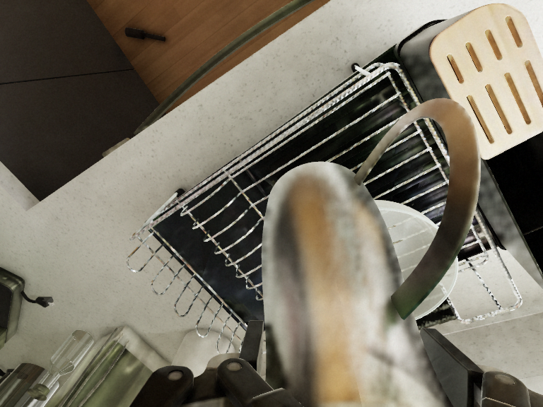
Operator: The curved green strip seen at (216, 58) is how far from the camera (cm)? Answer in a sentence.
Robot: The depth of the curved green strip seen at (216, 58) is 49.9 cm.
Operator: How far are the curved green strip seen at (216, 58) and the point at (229, 294) from each other (cm)? Answer in a sentence.
Robot: Measured point to point, the curved green strip seen at (216, 58) and the point at (229, 294) are 41.9 cm apart.
Operator: What is the depth value of the point at (229, 294) (cm)? Answer in a sentence.
Robot: The estimated depth of the point at (229, 294) from the camera is 56.0 cm.
Operator: From where this photo was taken, how far away is the metal drinkware container seen at (334, 326) (cm)? Answer in a sentence.
Robot: In camera coordinates, the metal drinkware container seen at (334, 326) has a depth of 10.8 cm.
Operator: Does the dish rack seen at (223, 226) or the clear glass container seen at (80, 347) sit farther from the camera? Answer in a sentence.
Robot: Comparing the dish rack seen at (223, 226) with the clear glass container seen at (80, 347), the object at greater depth is the clear glass container.
Operator: Is the point at (258, 67) less than 68 cm out from the lens? Return a boolean.
Robot: True
Operator: Find the difference in distance from the camera, the point at (114, 115) versus the point at (529, 162). I need it in cm. Answer in a sentence.
Robot: Behind the point at (529, 162), at a greater camera distance, sits the point at (114, 115), by 68.7 cm.
